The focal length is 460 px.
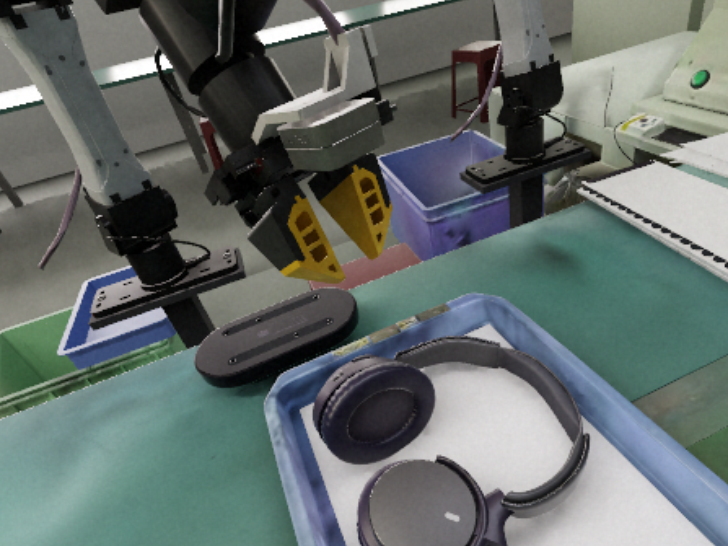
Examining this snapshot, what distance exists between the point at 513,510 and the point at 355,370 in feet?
0.473

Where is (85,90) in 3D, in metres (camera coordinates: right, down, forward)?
(-0.286, -0.188, 0.516)

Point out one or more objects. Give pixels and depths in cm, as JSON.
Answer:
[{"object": "black headphones", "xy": [450, 540], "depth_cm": 26.1}]

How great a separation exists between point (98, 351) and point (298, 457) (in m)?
1.226

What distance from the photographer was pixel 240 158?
0.277 m

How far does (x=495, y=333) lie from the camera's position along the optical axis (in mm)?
451

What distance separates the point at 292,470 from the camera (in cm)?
34.3

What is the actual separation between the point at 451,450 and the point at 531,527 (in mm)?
81

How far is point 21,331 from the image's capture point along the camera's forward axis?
1.701 meters

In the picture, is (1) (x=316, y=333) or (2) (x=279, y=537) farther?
(1) (x=316, y=333)

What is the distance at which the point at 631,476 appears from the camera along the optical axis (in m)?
0.303

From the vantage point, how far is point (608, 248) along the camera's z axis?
0.531m

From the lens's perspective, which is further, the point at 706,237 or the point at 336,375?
the point at 706,237

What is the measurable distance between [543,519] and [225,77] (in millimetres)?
347

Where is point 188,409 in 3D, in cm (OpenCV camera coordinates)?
(-17.3, 13.8, 47.2)

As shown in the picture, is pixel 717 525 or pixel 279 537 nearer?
pixel 717 525

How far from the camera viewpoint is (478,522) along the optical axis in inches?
10.56

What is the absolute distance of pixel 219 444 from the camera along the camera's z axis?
1.395 feet
